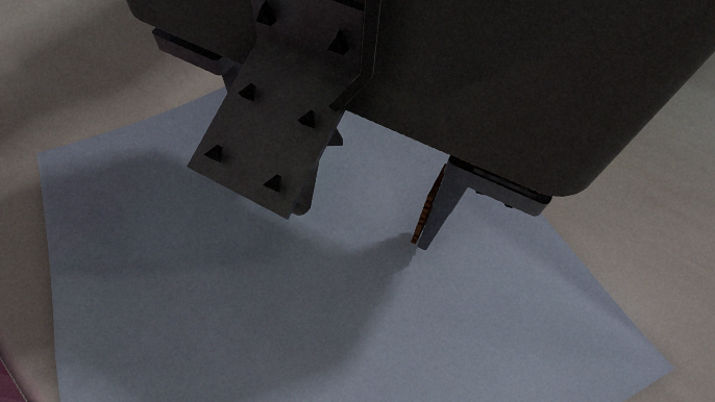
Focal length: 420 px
what is distance of the spot at pixel <592, 131> to the camera
0.077 m
depth from camera for the spot at pixel <280, 70>
0.096 m
distance from camera to the spot at pixel <41, 146>?
0.209 m
How far back from the lens is the spot at pixel <328, 311>?
0.171 m
Check: the spot at pixel <223, 7> nearer than 0.2 m to camera? Return a boolean.
true
camera to the spot at pixel <27, 140> distance pls
0.210 m
